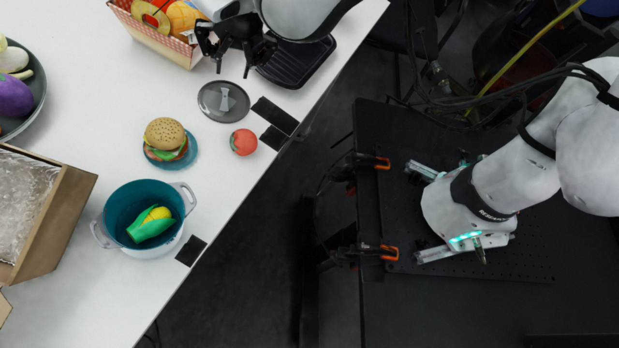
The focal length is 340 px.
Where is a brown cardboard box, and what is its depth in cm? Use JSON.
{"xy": [56, 231], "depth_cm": 47.2}
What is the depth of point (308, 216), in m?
1.446
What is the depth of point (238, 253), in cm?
136.6
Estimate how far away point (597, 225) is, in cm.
94.9
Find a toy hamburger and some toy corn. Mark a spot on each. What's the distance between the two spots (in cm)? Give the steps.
Toy hamburger: at (157, 137), depth ≈ 58.5 cm
Toy corn: at (150, 220), depth ≈ 54.9 cm
Offset across the image ≈ 13.8 cm
Depth offset = 58.5 - 54.9 = 3.6 cm
Distance = √(offset across the image² + depth offset²) = √(13.8² + 3.6²) = 14.3 cm
